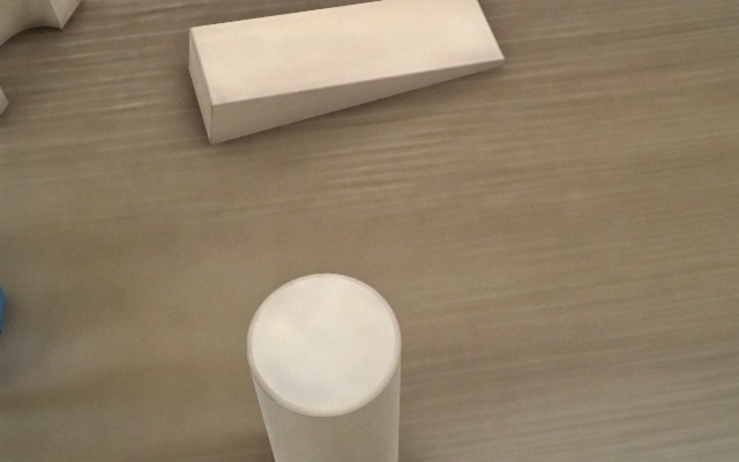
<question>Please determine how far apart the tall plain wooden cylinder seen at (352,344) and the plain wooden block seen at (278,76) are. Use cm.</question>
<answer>roughly 13.7 cm</answer>
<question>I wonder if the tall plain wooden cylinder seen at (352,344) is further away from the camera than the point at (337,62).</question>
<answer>no</answer>
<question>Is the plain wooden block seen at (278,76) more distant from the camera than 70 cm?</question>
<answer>no</answer>
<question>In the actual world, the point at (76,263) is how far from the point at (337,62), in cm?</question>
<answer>roughly 9.5 cm</answer>
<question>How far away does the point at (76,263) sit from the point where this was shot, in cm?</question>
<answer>roughly 33.3 cm</answer>
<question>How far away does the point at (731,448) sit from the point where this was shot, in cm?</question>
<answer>roughly 30.5 cm</answer>
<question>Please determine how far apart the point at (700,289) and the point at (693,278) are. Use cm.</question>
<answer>roughly 0.4 cm</answer>
